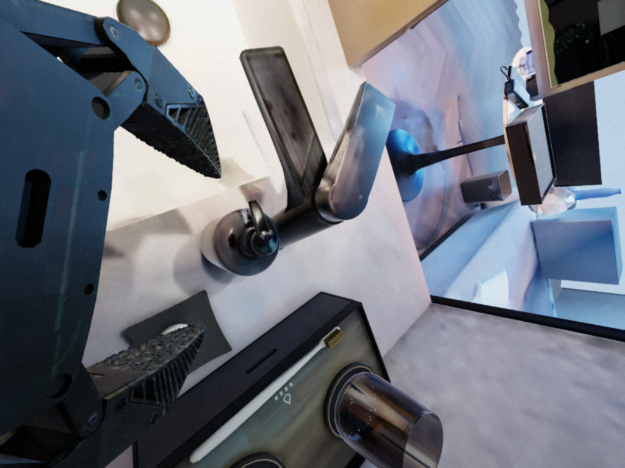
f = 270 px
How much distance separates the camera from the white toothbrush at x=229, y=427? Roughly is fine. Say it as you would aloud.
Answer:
twenty-four centimetres
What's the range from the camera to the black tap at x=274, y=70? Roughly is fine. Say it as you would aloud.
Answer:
twenty-two centimetres
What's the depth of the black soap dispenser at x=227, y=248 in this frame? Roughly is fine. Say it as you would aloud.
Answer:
twenty-four centimetres
